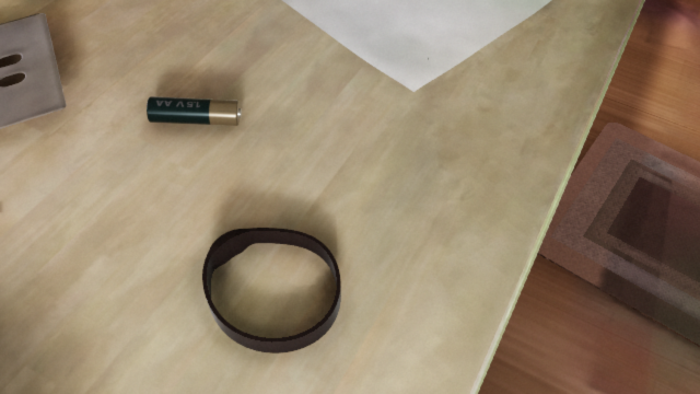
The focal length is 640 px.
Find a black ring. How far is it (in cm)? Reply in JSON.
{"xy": [232, 245], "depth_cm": 29.7}
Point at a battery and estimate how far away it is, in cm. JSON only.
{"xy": [196, 116], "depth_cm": 34.8}
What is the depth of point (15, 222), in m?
0.309
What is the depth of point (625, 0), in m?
0.468
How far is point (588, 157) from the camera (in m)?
1.658
